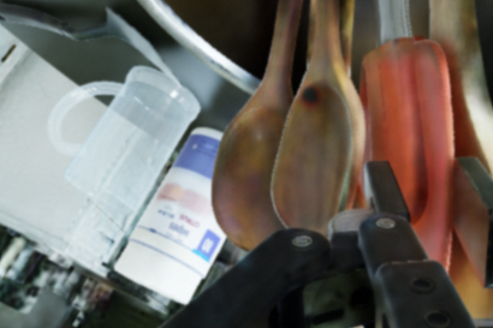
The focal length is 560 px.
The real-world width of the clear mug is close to 13.3 centimetres.
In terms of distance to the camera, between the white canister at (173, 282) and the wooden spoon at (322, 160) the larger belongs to the white canister.
